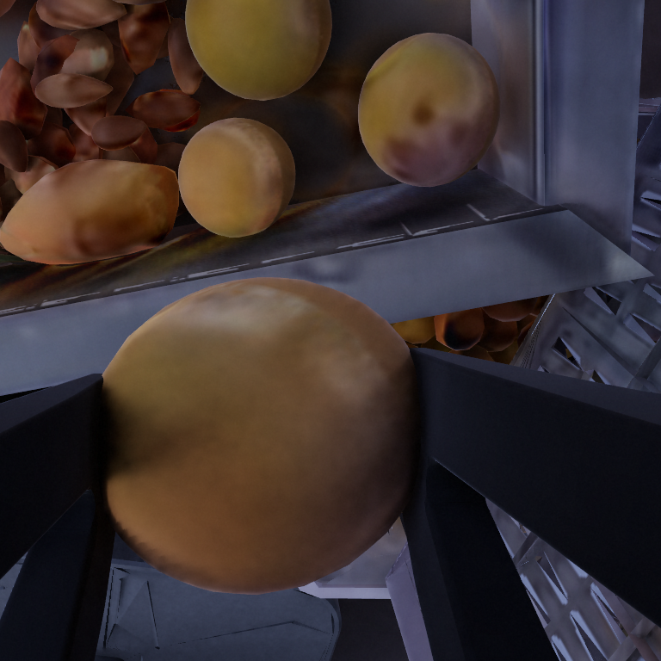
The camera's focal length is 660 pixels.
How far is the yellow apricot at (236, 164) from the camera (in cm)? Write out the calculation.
True size: about 3.5 cm
Opposite edges: (236, 118), (236, 237)
Apparent size = 237 - 118 = 119 px
Depth = focal length * true size / apparent size = 660 * 3.5 / 119 = 19.4 cm
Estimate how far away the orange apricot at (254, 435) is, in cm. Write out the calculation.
True size: about 3.2 cm
Opposite edges: (98, 435), (420, 435)
Apparent size = 420 - 98 = 322 px
Depth = focal length * true size / apparent size = 660 * 3.2 / 322 = 6.6 cm
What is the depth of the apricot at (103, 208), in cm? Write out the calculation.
True size: about 5.4 cm
Opposite edges: (3, 223), (178, 198)
Apparent size = sqrt((178 - 3)^2 + (223 - 198)^2) = 177 px
Depth = focal length * true size / apparent size = 660 * 5.4 / 177 = 20.1 cm
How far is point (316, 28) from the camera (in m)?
0.18
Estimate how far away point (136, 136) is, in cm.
20.3
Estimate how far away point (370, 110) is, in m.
0.19
